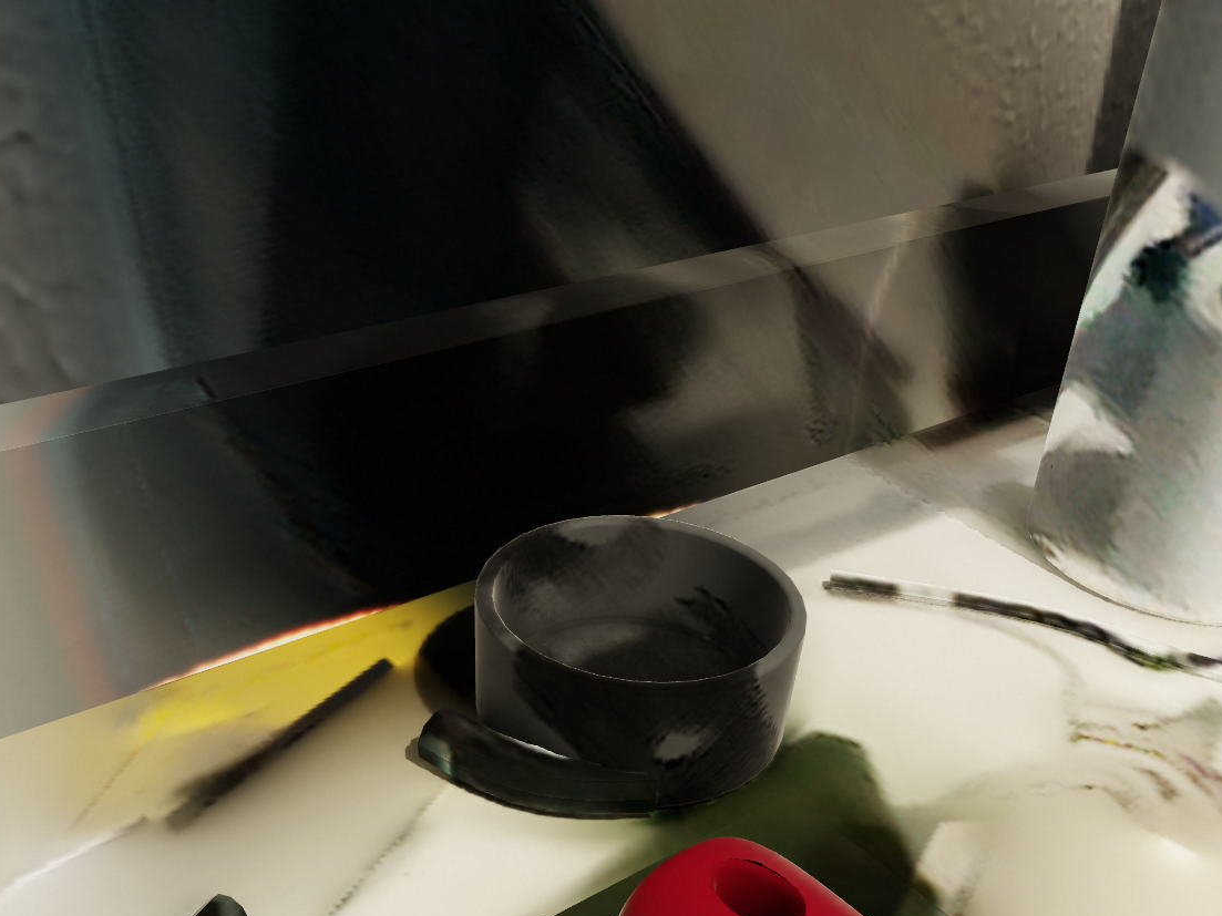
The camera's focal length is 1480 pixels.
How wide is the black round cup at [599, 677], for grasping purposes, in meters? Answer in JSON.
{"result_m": 0.052}
